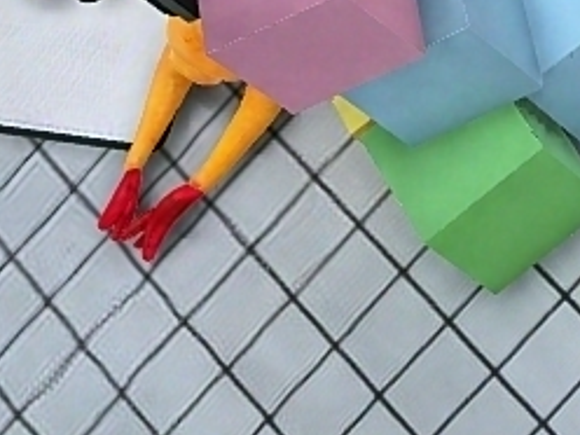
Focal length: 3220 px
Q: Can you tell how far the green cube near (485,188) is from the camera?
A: roughly 146 cm
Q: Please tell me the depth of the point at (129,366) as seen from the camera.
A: roughly 162 cm
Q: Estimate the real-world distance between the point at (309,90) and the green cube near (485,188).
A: roughly 10 cm
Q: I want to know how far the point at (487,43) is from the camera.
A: roughly 142 cm
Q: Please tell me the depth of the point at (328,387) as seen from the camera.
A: roughly 155 cm
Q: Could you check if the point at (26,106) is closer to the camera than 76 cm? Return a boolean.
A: false
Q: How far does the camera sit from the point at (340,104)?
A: roughly 152 cm
